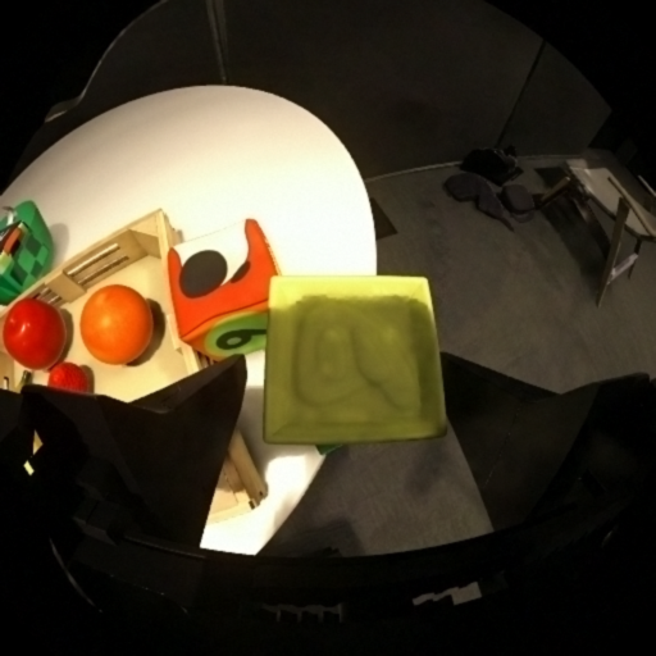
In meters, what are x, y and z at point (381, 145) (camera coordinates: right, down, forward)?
(0.243, -0.835, 1.151)

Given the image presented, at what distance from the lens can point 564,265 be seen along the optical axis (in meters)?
1.239

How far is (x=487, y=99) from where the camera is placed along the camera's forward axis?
1.025 meters

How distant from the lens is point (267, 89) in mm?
713

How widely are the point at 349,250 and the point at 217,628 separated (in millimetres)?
300

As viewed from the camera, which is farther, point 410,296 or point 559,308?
point 559,308

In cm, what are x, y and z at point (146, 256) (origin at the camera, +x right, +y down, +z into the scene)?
(-20.4, -8.0, 28.1)

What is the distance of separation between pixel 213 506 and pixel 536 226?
1.877 metres

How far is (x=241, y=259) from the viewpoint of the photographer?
0.623ft

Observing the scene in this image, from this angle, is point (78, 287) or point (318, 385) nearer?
point (318, 385)

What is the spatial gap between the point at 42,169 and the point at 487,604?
0.878m

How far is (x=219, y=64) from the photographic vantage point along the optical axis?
596 mm

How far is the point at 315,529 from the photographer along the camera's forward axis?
0.799 metres

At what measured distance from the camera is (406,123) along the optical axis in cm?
107.0

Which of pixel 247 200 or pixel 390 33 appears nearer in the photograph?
pixel 247 200

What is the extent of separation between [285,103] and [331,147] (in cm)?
17.8

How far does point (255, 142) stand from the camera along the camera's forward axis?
0.363 meters
